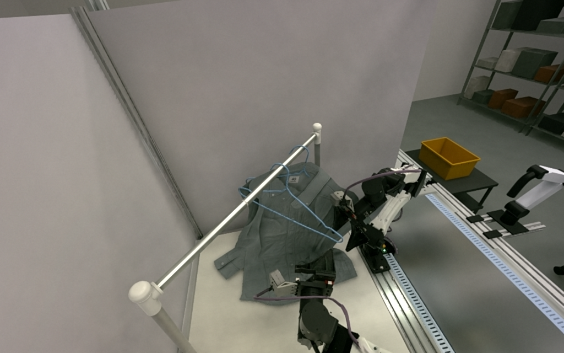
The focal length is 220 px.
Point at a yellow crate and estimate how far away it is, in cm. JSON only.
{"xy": [443, 161], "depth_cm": 174.8}
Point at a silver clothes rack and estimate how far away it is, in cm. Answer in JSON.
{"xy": [145, 299], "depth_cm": 35.3}
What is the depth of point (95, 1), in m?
0.628
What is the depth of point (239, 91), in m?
0.781
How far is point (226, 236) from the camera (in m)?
1.119
